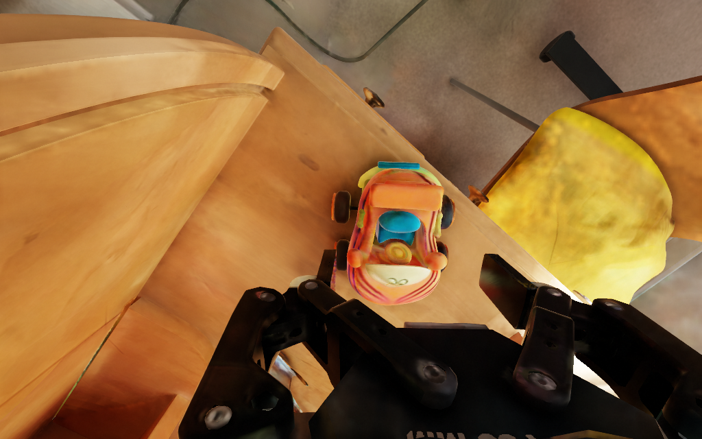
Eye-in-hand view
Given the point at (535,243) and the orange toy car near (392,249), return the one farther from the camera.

The point at (535,243) sits farther back.

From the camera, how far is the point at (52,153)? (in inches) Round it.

It's 3 in away.

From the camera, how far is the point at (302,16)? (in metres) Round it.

Looks like 0.81 m.

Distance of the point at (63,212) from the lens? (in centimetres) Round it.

That's 11 cm.

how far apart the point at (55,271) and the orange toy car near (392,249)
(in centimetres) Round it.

19 cm or so.

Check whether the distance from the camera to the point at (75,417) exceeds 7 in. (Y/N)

Y

